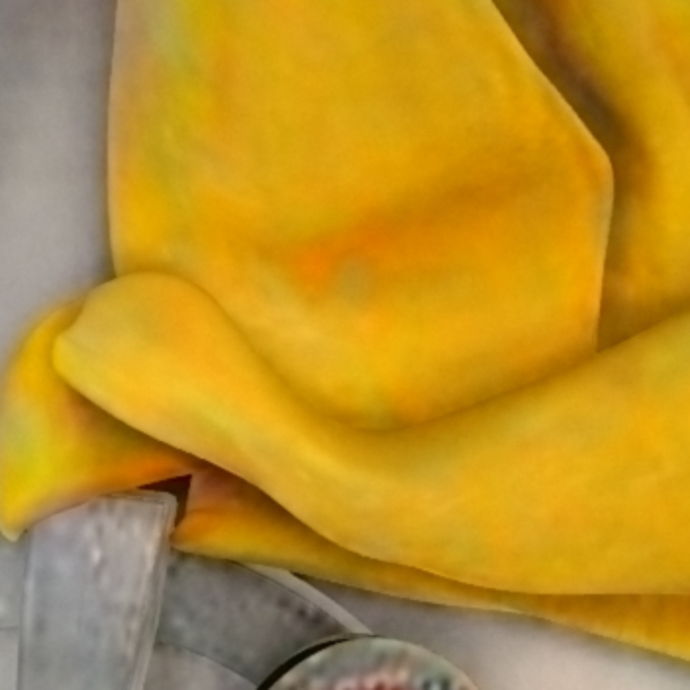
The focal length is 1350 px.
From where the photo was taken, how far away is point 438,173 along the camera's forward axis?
0.564 feet

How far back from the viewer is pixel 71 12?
201 millimetres

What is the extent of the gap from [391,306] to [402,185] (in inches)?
0.62

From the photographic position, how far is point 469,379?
171 mm

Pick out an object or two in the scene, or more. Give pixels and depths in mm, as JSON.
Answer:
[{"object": "yellow cloth", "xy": [449, 326], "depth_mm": 170}]

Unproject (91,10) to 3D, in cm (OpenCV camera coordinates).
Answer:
(-3.8, -5.0, 20.1)

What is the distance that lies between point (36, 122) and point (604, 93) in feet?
0.28

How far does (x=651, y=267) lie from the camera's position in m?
0.17

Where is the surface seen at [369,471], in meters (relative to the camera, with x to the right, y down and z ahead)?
(0.003, 0.015, 0.166)

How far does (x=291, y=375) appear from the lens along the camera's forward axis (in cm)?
17.3

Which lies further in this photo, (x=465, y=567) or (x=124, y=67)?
(x=124, y=67)

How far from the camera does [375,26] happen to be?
16.1cm

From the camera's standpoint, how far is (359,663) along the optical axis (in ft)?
0.54

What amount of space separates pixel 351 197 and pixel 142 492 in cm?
4.7

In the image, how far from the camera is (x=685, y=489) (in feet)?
0.54

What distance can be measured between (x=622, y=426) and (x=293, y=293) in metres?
0.04

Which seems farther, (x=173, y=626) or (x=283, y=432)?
(x=173, y=626)

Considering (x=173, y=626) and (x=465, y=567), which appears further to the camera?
(x=173, y=626)
